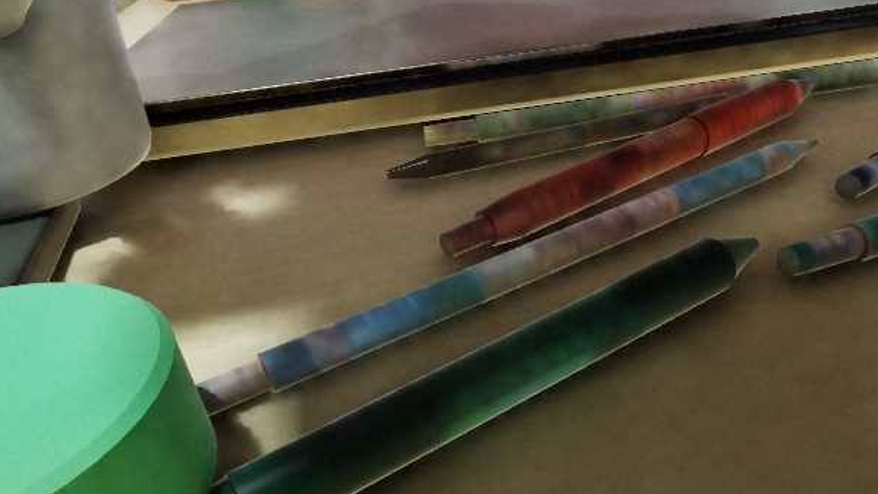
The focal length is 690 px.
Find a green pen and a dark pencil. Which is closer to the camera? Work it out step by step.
Green pen: at (304, 480), depth ≈ 10.4 cm
Dark pencil: at (674, 110), depth ≈ 22.8 cm
Depths: 10.4 < 22.8
Closer: green pen
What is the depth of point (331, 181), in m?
0.23
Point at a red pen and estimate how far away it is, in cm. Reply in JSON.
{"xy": [638, 160], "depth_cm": 19.1}
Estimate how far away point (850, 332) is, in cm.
13.4
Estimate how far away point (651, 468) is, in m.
0.11
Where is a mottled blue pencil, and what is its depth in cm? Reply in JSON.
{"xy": [504, 270], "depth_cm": 15.4}
